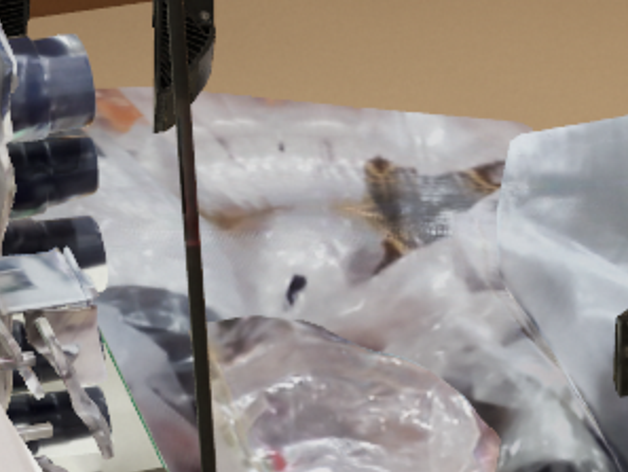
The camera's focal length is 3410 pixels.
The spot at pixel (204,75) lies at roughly 1.46 meters from the camera.
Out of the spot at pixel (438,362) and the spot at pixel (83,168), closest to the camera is the spot at pixel (83,168).
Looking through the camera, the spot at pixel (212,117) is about 2.29 meters away.
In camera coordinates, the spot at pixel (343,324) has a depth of 2.10 meters.
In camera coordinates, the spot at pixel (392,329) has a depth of 2.07 meters.
